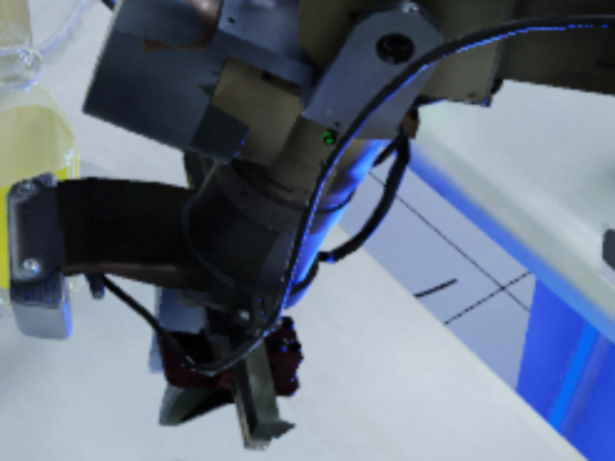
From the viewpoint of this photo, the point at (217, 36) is 45.5 cm away.
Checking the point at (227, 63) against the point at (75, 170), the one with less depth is the point at (227, 63).
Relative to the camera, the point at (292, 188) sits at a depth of 49.4 cm.
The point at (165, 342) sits 51.7 cm from the camera.
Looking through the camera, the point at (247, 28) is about 45.9 cm away.
